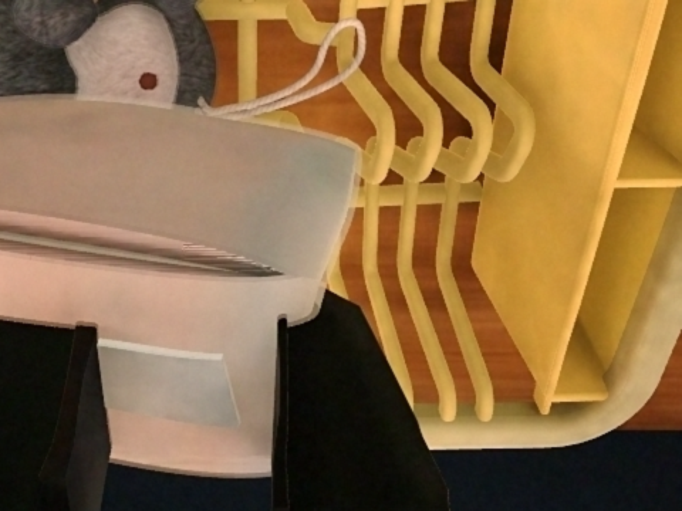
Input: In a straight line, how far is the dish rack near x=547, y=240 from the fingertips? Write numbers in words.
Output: Ninety millimetres.
